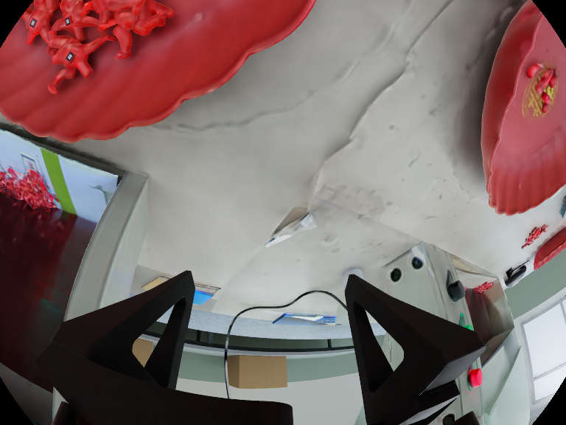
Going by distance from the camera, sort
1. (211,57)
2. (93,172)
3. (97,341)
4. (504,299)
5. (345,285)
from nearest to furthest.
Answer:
(97,341) < (211,57) < (93,172) < (345,285) < (504,299)

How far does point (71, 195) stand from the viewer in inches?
6.26

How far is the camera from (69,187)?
150 millimetres

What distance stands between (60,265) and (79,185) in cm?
9.1

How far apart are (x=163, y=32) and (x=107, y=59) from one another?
4.2 centimetres

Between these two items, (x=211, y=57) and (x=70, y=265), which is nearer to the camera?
(x=211, y=57)

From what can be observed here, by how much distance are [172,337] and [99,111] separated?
123 mm

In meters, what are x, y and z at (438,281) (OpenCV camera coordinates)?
(0.207, 0.091, 0.240)

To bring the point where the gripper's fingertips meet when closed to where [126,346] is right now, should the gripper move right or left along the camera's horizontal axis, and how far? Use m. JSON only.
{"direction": "left", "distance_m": 0.043}

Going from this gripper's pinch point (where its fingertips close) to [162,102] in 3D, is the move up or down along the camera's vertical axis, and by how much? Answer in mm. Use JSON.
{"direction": "up", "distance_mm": 86}

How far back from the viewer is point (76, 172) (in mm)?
137

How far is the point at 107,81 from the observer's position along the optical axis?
0.285 ft

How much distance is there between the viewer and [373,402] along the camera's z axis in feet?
0.220

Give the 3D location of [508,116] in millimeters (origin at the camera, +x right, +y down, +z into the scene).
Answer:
(203, -86, 115)

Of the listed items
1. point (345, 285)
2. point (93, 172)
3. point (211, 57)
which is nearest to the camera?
point (211, 57)

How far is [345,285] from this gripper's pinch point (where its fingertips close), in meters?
0.243

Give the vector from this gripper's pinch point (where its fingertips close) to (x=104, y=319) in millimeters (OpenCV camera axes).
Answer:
(-49, -4, -66)

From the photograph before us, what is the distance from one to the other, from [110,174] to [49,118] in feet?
0.251

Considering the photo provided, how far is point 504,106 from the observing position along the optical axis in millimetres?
72

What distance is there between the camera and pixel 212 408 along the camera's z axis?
31 mm

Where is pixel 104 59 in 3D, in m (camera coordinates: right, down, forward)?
(-0.109, -0.094, 0.084)

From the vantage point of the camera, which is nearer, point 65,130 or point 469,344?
point 469,344

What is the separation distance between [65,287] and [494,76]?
0.394 meters

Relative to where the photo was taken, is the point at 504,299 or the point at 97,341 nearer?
the point at 97,341

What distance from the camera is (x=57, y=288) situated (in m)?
0.136

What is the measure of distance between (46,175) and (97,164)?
75 mm

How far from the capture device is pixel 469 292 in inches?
19.75
